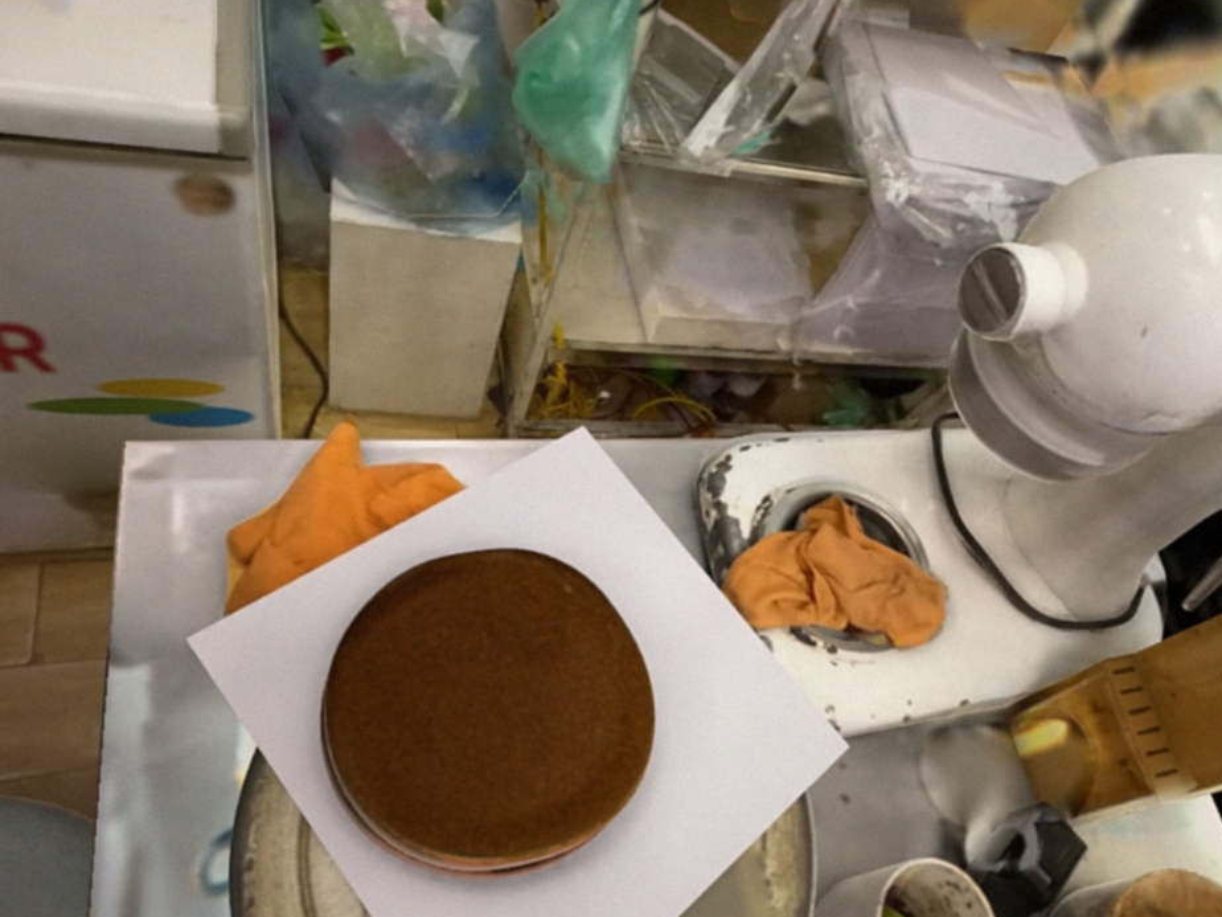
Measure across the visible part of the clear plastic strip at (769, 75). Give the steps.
True size ≈ 6.3 cm
Endpoints: (748, 60), (794, 92)
Size in pixels = √((794 − 748)² + (92 − 60)²) = 56 px
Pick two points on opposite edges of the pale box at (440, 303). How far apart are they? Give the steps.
True size ≈ 24.8 cm
Endpoints: (329, 303), (507, 303)
Size in pixels = 507 − 329 = 178 px
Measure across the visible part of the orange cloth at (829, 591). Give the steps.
True size ≈ 12.0 cm
Endpoints: (764, 536), (892, 645)
Size in pixels = √((892 − 764)² + (645 − 536)²) = 168 px
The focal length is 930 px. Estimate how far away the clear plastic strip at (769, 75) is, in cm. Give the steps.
Distance = focal length × true size ÷ size in pixels = 930 × 6.3 ÷ 56 = 104.6 cm
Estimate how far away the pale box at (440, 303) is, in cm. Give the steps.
Distance = focal length × true size ÷ size in pixels = 930 × 24.8 ÷ 178 = 129.6 cm
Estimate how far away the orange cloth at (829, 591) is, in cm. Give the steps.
Distance = focal length × true size ÷ size in pixels = 930 × 12.0 ÷ 168 = 66.4 cm
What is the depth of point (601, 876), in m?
0.463
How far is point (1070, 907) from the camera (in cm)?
63.8
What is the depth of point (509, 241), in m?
1.253
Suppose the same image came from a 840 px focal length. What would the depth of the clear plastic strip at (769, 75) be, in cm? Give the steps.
Distance = focal length × true size ÷ size in pixels = 840 × 6.3 ÷ 56 = 94.5 cm
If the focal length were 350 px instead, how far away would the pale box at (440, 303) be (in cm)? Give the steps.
Distance = focal length × true size ÷ size in pixels = 350 × 24.8 ÷ 178 = 48.8 cm
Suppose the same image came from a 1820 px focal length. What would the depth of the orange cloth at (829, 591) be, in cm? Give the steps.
Distance = focal length × true size ÷ size in pixels = 1820 × 12.0 ÷ 168 = 130.0 cm
